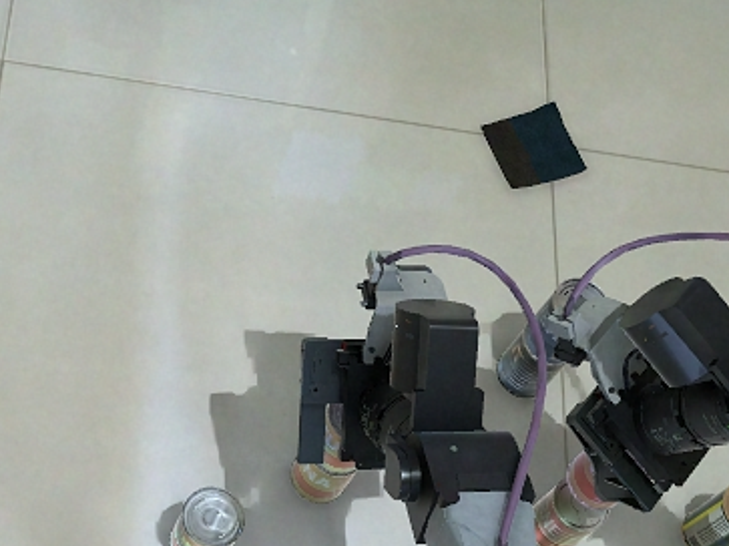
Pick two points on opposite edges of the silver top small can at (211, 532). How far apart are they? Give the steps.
Physical size ≈ 5.1 cm
Edge pixels: (178, 516), (233, 543)
Size in the image = √((233 − 178)² + (543 − 516)²) = 61 px
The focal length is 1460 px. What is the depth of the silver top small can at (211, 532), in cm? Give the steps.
Depth = focal length × physical size ÷ size in the image = 1460 × 5.1 ÷ 61 = 122.1 cm
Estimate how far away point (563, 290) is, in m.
1.309
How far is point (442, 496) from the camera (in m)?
0.921
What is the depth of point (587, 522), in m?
1.296
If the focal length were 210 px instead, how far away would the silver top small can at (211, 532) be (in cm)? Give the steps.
Depth = focal length × physical size ÷ size in the image = 210 × 5.1 ÷ 61 = 17.6 cm
